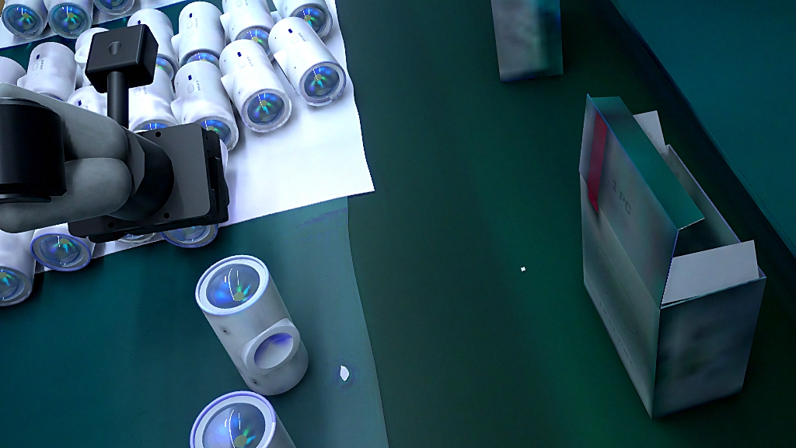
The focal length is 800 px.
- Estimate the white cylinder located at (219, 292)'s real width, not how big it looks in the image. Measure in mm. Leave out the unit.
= 47
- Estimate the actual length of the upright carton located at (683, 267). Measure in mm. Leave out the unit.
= 202
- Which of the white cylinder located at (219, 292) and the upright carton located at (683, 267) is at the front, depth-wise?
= upright carton
